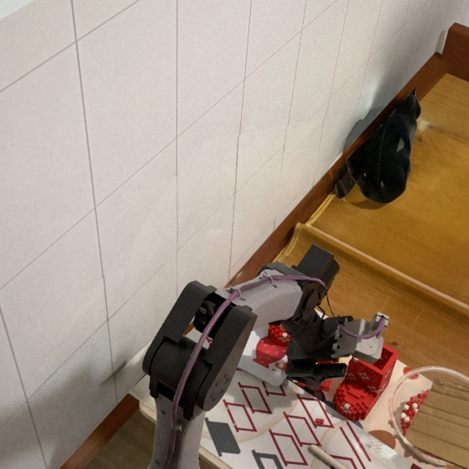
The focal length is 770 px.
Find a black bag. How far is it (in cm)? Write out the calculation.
Position in the image: (385, 182)
Endpoints: (371, 135), (410, 173)
Span in pixels = sqrt((410 - 371)**2 + (173 - 135)**2) = 54 px
Actual span ~ 15.4 cm
Depth = focal length * actual span / span in pixels = 770 * 15.4 / 54 = 219.6 cm
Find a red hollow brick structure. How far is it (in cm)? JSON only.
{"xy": [361, 389], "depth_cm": 128.4}
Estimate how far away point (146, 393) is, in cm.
131.1
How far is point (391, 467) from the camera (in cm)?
123.8
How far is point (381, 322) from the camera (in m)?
1.14
